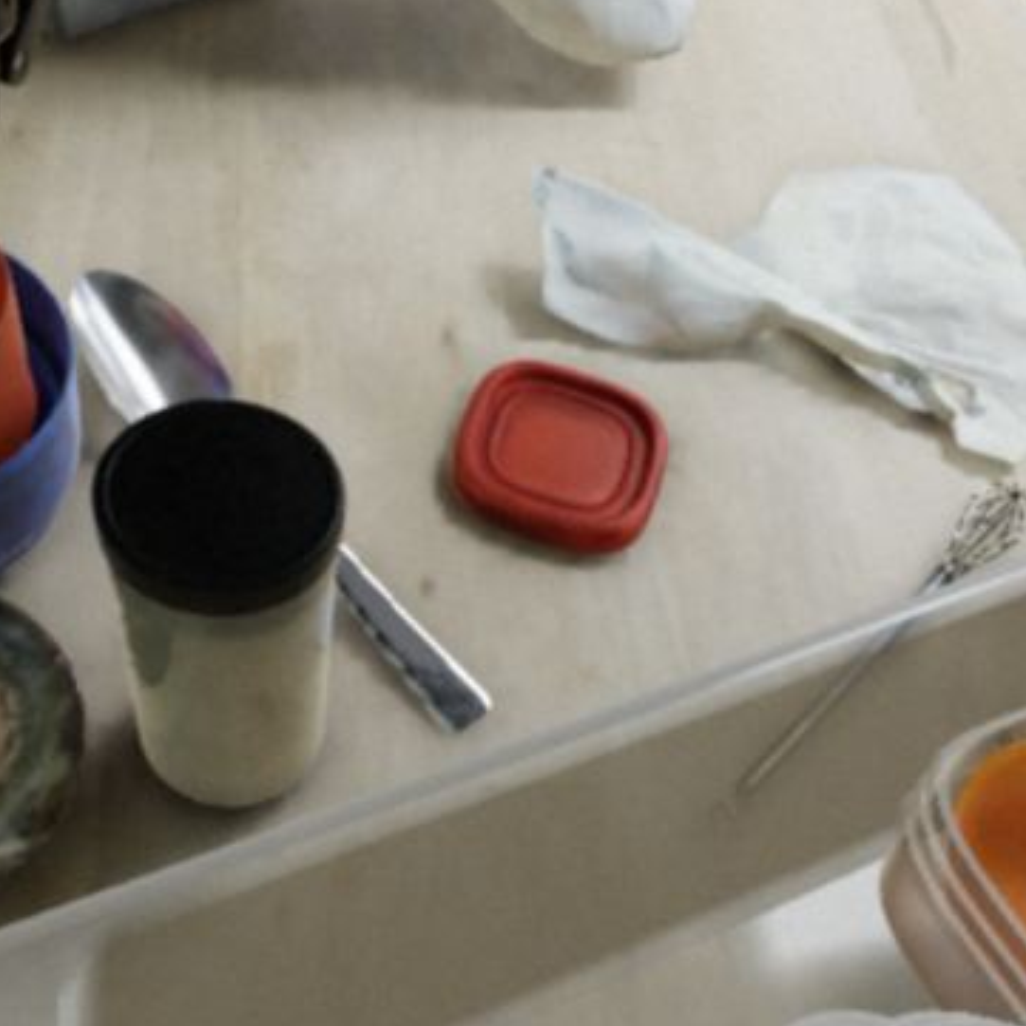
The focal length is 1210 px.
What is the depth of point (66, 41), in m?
0.464
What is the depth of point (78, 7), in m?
0.458
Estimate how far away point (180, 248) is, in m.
0.418
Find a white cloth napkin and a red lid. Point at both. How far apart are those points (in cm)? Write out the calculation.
White cloth napkin: pixel (882, 274), depth ≈ 47.4 cm
Red lid: pixel (564, 484), depth ≈ 38.5 cm
Difference in the image plane ≈ 15.9 cm
Depth difference = 47.4 − 38.5 = 8.9 cm
Straight-line distance = √(difference in the image plane² + depth difference²) = √(15.9² + 8.9²) = 18.2 cm
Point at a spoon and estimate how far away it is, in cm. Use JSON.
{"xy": [132, 365], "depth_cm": 37.5}
